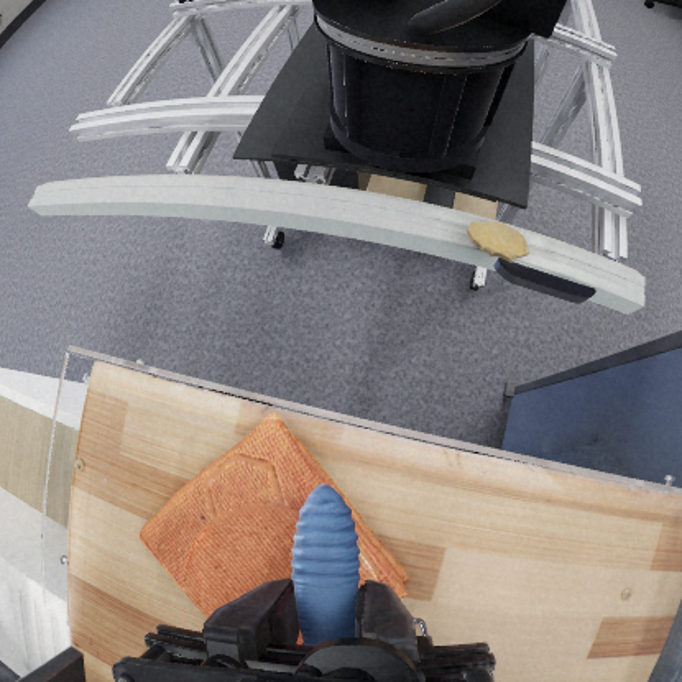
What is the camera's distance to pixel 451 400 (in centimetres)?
76.4

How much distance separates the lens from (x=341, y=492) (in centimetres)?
17.5

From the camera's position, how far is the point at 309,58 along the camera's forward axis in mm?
244

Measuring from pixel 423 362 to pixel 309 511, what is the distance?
688 mm

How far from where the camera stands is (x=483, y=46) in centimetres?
11.1

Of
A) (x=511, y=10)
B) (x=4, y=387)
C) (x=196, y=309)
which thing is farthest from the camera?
(x=196, y=309)

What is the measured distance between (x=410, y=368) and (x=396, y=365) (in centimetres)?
2.8

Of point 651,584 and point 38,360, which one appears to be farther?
point 38,360

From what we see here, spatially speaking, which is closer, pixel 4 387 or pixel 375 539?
pixel 375 539

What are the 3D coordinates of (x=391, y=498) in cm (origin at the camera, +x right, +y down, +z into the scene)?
(2.4, 7.5, 17.5)

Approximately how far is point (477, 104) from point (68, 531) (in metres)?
0.327

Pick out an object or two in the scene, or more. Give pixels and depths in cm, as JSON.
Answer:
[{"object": "spoon", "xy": [324, 605], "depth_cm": 10.9}]

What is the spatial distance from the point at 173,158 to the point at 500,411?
72.5cm

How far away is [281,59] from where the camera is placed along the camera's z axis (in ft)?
3.432

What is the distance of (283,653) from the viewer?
84 mm

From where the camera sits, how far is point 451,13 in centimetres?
9.2

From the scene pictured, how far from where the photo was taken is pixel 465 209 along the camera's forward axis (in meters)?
0.763

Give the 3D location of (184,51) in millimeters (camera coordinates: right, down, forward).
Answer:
(-600, -1097, 1126)
